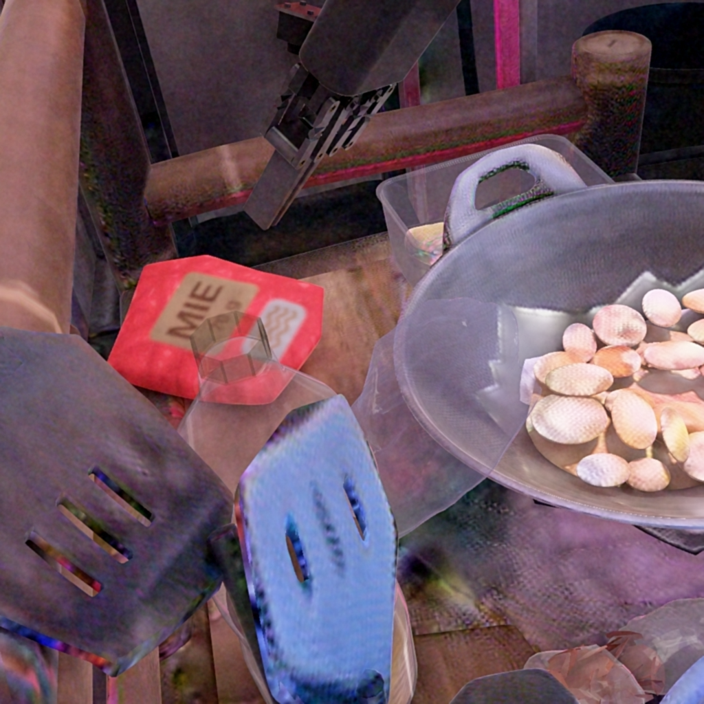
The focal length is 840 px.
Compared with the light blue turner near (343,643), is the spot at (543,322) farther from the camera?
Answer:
Yes
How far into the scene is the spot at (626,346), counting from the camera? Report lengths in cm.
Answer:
56.3
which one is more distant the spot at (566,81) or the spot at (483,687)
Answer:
spot at (566,81)
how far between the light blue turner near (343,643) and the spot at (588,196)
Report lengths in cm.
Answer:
47.3
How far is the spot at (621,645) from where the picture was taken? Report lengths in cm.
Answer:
41.6
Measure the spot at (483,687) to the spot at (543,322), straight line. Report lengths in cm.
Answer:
37.2
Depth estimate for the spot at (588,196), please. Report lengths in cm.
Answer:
62.3
